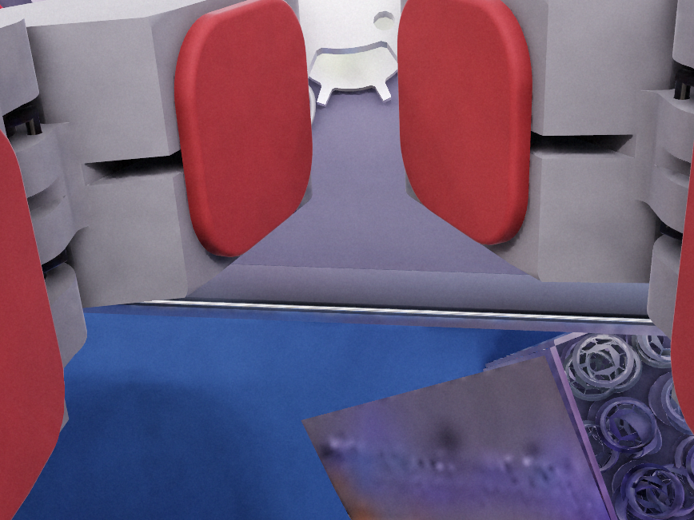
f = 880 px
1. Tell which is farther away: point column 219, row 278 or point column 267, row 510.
Point column 267, row 510.
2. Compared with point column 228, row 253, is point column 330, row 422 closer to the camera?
No.
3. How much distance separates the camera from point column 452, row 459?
0.536 metres.
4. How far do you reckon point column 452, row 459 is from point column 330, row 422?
0.080 metres.
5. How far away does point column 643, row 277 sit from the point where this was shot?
0.105 metres.
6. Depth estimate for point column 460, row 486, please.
0.531 metres.
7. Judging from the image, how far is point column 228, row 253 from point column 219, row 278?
0.111 metres.
